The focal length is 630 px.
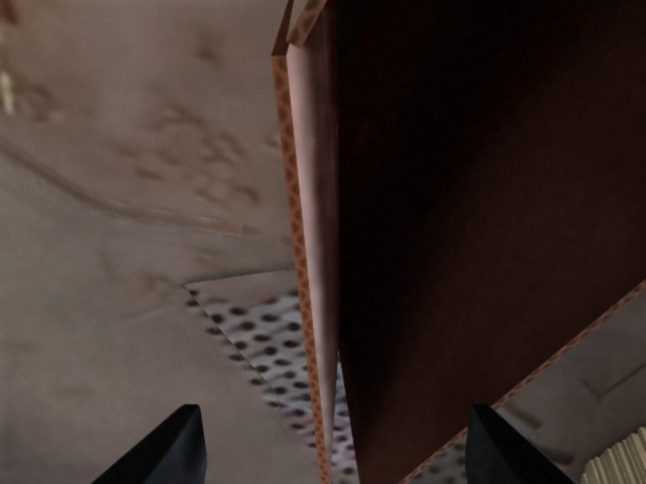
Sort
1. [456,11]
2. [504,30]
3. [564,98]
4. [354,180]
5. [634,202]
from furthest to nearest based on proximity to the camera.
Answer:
[354,180] → [456,11] → [504,30] → [564,98] → [634,202]

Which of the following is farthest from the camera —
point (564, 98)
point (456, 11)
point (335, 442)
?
point (335, 442)

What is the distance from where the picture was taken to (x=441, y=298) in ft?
0.692

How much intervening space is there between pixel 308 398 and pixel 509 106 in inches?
22.16

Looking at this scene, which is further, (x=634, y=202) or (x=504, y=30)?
(x=504, y=30)

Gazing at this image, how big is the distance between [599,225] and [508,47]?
0.307ft

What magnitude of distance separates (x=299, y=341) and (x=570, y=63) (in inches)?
19.77

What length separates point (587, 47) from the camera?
18.4cm

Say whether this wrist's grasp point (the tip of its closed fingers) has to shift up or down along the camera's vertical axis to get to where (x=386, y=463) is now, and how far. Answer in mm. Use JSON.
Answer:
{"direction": "down", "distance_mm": 40}

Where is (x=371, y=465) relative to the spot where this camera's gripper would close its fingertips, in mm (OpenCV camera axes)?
(15, 43, 105)

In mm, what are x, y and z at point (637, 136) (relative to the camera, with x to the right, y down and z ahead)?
(79, -26, 159)

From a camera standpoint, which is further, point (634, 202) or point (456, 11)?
point (456, 11)

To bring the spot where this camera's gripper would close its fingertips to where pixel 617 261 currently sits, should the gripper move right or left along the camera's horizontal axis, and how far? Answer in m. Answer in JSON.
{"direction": "right", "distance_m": 0.069}

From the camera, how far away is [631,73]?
16.6 centimetres

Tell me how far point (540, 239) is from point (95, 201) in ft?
1.486

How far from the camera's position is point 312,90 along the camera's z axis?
0.161 metres

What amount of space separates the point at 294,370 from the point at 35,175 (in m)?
0.326

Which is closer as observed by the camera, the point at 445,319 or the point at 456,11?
the point at 445,319

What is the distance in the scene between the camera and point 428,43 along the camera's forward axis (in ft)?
1.008

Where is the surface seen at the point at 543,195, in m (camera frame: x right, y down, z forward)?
(0.063, -0.014, 0.182)

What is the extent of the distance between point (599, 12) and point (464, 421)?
0.411 feet

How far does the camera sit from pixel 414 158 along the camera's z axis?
10.48 inches

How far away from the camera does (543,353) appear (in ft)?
0.542

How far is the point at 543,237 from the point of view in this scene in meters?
0.177

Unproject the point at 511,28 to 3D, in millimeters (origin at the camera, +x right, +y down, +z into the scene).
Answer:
(69, -78, 232)

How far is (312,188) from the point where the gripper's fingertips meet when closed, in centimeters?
6.6

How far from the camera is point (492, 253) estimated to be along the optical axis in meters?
0.195
